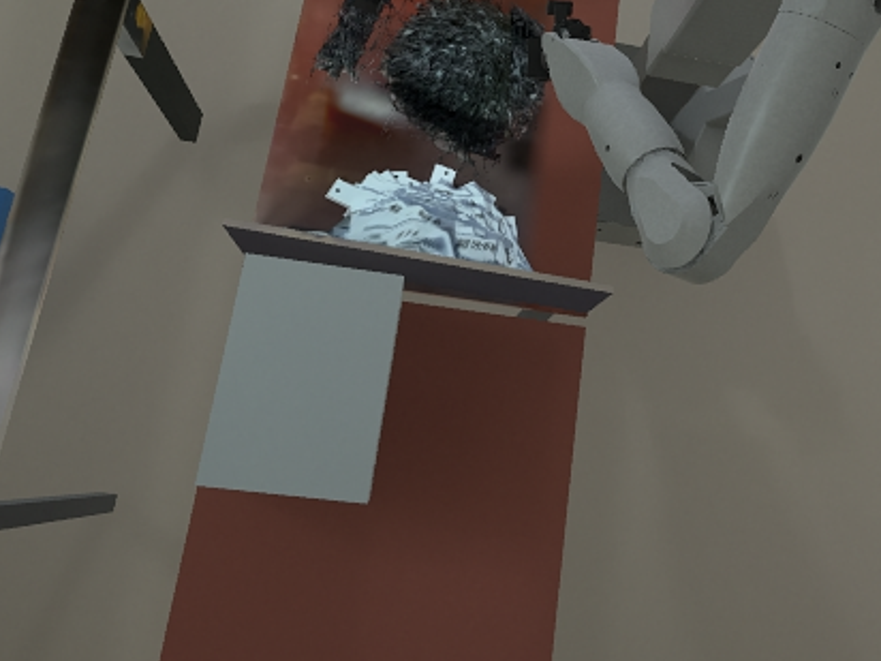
Question: Does the pale grey box fit in 2 ft of space side to side? Write 1 for yes and 0 for no.
Answer: 1

